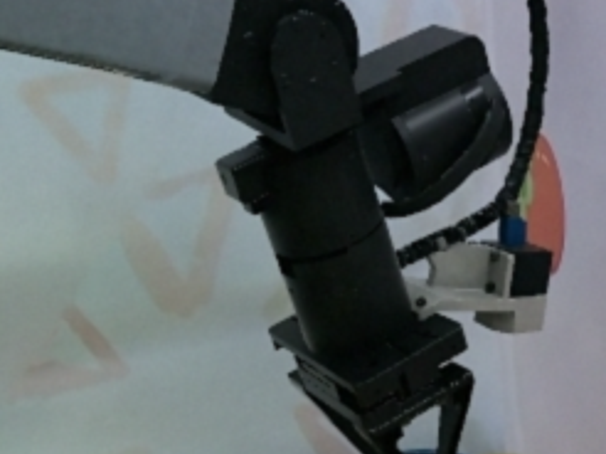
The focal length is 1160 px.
Now find how far the spot at [420, 356] is from the spot at [94, 40]. In m, please. No need to be exact.
0.21
Depth-wise, the spot at [218, 8] or the spot at [412, 297]: which comes first?
spot at [218, 8]
How far is the spot at [218, 8] to the spot at [412, 297] (m)? No need to be exact.
0.19
Depth check: is the spot at [94, 40] in front of the spot at [420, 356] from the camera's point of view?
Yes
Camera-to-spot at [434, 344] range (m)? No need to be exact.
0.55
How far from the camera would you say the spot at [432, 304] is (m)? No need to be exact.
0.58
